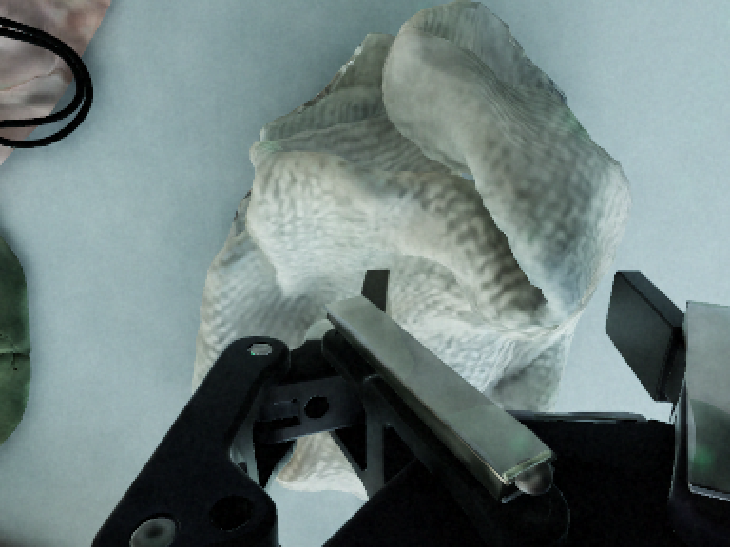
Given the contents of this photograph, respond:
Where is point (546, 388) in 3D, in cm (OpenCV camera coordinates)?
(7.7, 4.9, 22.6)

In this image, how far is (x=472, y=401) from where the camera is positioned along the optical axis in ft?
0.274

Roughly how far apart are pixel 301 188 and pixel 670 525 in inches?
4.83

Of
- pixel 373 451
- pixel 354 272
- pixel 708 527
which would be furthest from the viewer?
pixel 354 272

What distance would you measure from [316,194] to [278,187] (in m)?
0.012

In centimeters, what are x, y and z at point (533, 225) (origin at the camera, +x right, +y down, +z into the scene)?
(4.5, -1.3, 14.4)

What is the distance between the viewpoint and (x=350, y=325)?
0.350ft

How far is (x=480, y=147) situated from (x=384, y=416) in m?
0.089

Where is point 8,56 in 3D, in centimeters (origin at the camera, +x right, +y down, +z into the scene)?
(-14.0, -8.6, 22.3)

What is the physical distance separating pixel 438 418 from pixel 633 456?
0.034m

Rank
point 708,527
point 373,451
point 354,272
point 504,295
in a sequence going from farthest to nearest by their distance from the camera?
point 354,272, point 504,295, point 373,451, point 708,527

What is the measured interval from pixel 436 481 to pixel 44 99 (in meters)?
0.228

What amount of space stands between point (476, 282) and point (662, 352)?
0.050 metres

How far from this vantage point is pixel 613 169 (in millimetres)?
171

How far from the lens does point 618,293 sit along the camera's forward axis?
0.503 ft

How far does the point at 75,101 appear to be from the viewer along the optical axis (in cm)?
22.7

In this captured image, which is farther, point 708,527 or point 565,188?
point 565,188

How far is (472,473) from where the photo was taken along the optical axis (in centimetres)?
7.5

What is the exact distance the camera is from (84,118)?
23.3cm

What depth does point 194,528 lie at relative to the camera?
73mm

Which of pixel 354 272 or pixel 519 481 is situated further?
pixel 354 272

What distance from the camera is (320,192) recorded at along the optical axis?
0.161 metres

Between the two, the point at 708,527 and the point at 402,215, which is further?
the point at 402,215
